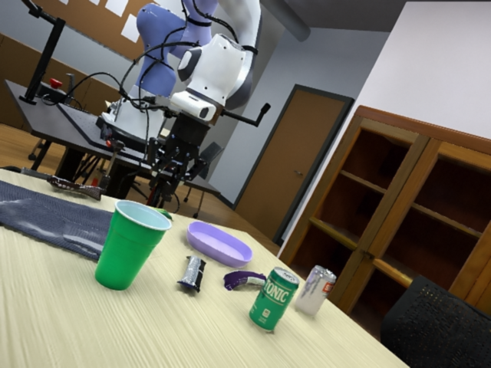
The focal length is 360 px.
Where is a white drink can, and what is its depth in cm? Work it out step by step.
Pixel: (316, 294)
Edges: (302, 313), (326, 269)
Apparent span = √((326 - 302)² + (313 - 269)²) = 50 px
Real span ≈ 11.5 cm
Distance = focal length · real span / apparent span = 360 · 11.5 / 50 = 82.8 cm
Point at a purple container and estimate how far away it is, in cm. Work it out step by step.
Pixel: (240, 254)
Edges: (187, 228), (249, 261)
Apparent span = √((249 - 187)² + (261 - 228)²) = 70 px
Real span ≈ 17.9 cm
Distance = focal length · real span / apparent span = 360 · 17.9 / 70 = 92.1 cm
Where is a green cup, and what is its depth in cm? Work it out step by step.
Pixel: (129, 252)
Edges: (121, 290), (145, 205)
Apparent span = √((145 - 121)² + (290 - 205)²) = 88 px
Real span ≈ 13.6 cm
Distance = focal length · real span / apparent span = 360 · 13.6 / 88 = 55.6 cm
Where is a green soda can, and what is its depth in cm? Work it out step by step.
Pixel: (280, 298)
Edges: (258, 328), (288, 271)
Apparent span = √((288 - 258)² + (328 - 271)²) = 64 px
Real span ≈ 11.6 cm
Distance = focal length · real span / apparent span = 360 · 11.6 / 64 = 65.2 cm
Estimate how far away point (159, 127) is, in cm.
120.9
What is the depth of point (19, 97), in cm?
108.4
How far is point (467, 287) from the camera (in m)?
1.38
